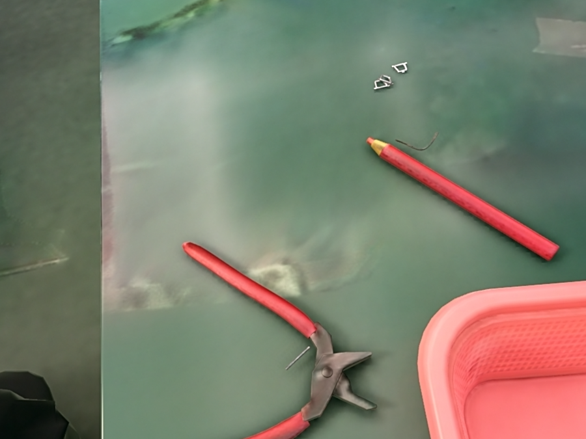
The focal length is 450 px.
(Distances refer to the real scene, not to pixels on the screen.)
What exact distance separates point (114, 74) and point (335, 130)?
19.4 cm

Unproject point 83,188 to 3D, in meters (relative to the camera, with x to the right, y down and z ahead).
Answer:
(-0.551, -0.082, 1.165)

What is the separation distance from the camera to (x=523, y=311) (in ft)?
0.662

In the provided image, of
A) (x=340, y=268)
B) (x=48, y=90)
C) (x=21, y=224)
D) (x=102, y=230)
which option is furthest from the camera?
(x=48, y=90)

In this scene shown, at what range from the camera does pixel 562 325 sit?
0.676 ft

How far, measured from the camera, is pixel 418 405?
24.4 centimetres

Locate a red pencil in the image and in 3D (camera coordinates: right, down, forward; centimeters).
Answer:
(396, 157), at (7.0, -4.3, 30.8)

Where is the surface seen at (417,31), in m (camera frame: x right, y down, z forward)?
(0.104, -0.157, 0.378)

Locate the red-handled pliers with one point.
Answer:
[281,433]

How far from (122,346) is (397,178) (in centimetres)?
20.8

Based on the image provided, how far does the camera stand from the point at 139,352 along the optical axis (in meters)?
0.263

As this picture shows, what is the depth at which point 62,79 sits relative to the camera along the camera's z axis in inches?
53.42

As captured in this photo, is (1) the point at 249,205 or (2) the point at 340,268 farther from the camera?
(1) the point at 249,205

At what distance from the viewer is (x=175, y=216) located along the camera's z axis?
12.02 inches

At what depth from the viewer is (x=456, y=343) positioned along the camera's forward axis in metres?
0.198

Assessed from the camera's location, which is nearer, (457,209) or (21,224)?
(457,209)

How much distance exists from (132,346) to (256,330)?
0.075 meters

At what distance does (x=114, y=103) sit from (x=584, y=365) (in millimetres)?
360

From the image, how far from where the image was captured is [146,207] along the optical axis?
0.310m
